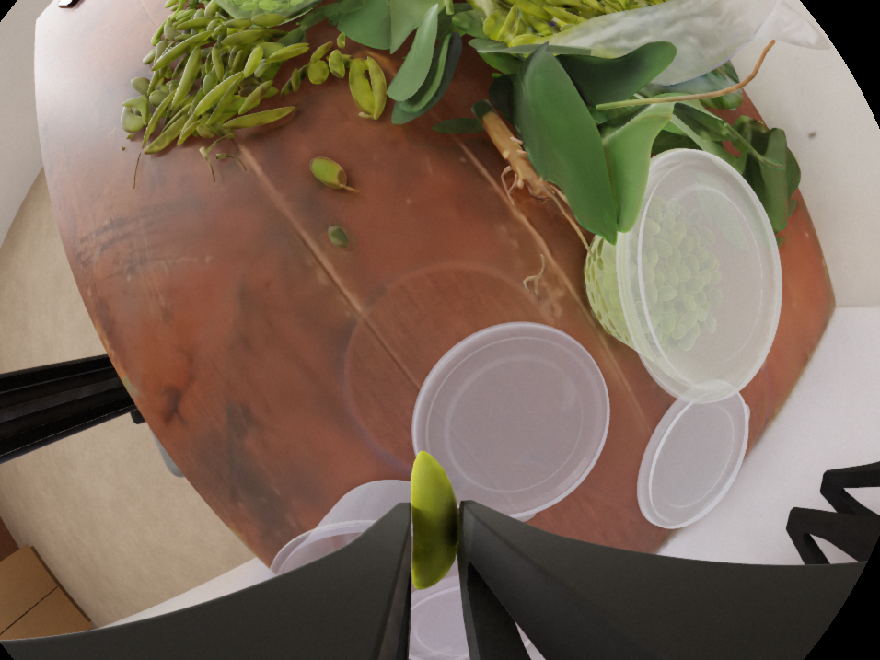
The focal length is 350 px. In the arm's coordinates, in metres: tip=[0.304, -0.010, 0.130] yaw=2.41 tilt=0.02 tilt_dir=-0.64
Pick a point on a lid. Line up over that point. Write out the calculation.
Lid: at (708, 257)
Going straight down, the gripper lands at: (424, 396)
Error right in the picture ~ 0.126 m
Error up in the picture ~ 0.073 m
Picture right, in the arm's axes = (cos(yaw), sin(yaw)) = (cos(2.41), sin(2.41)) = (-0.744, 0.668)
Picture up, in the arm's axes = (-sin(yaw), cos(yaw)) = (-0.668, -0.744)
Move = error right * picture right + error up * picture up = 0.126 * (-0.744, 0.668) + 0.073 * (-0.668, -0.744) = (-0.143, 0.030) m
Target = tip + move = (0.304, -0.010) + (-0.143, 0.030) = (0.161, 0.020) m
Length of the move = sqrt((-0.143)**2 + 0.030**2) = 0.146 m
Lined up before moving (within 0.02 m)? 0.146 >= 0.02, so no
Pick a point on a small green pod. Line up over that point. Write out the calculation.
Small green pod: at (331, 169)
Going straight down, the gripper lands at: (424, 396)
Error right in the picture ~ -0.051 m
Error up in the picture ~ 0.125 m
Picture right, in the arm's axes = (cos(yaw), sin(yaw)) = (cos(2.41), sin(2.41)) = (-0.744, 0.668)
Picture up, in the arm's axes = (-sin(yaw), cos(yaw)) = (-0.668, -0.744)
Move = error right * picture right + error up * picture up = -0.051 * (-0.744, 0.668) + 0.125 * (-0.668, -0.744) = (-0.046, -0.127) m
Target = tip + move = (0.304, -0.010) + (-0.046, -0.127) = (0.258, -0.137) m
Length of the move = sqrt((-0.046)**2 + (-0.127)**2) = 0.135 m
Lined up before moving (within 0.02 m)? 0.135 >= 0.02, so no
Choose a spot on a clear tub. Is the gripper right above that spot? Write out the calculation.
Clear tub: at (615, 292)
Going straight down, the gripper lands at: (424, 396)
Error right in the picture ~ 0.084 m
Error up in the picture ~ 0.056 m
Picture right, in the arm's axes = (cos(yaw), sin(yaw)) = (cos(2.41), sin(2.41)) = (-0.744, 0.668)
Picture up, in the arm's axes = (-sin(yaw), cos(yaw)) = (-0.668, -0.744)
Move = error right * picture right + error up * picture up = 0.084 * (-0.744, 0.668) + 0.056 * (-0.668, -0.744) = (-0.100, 0.014) m
Target = tip + move = (0.304, -0.010) + (-0.100, 0.014) = (0.204, 0.004) m
Length of the move = sqrt((-0.100)**2 + 0.014**2) = 0.101 m
Lined up (within 0.02 m)? 0.101 >= 0.02, so no
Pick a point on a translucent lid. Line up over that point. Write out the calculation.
Translucent lid: at (675, 497)
Going straight down, the gripper lands at: (424, 396)
Error right in the picture ~ 0.191 m
Error up in the picture ~ -0.090 m
Picture right, in the arm's axes = (cos(yaw), sin(yaw)) = (cos(2.41), sin(2.41)) = (-0.744, 0.668)
Picture up, in the arm's axes = (-sin(yaw), cos(yaw)) = (-0.668, -0.744)
Move = error right * picture right + error up * picture up = 0.191 * (-0.744, 0.668) + (-0.090) * (-0.668, -0.744) = (-0.082, 0.195) m
Target = tip + move = (0.304, -0.010) + (-0.082, 0.195) = (0.222, 0.185) m
Length of the move = sqrt((-0.082)**2 + 0.195**2) = 0.212 m
Lined up before moving (within 0.02 m)? 0.212 >= 0.02, so no
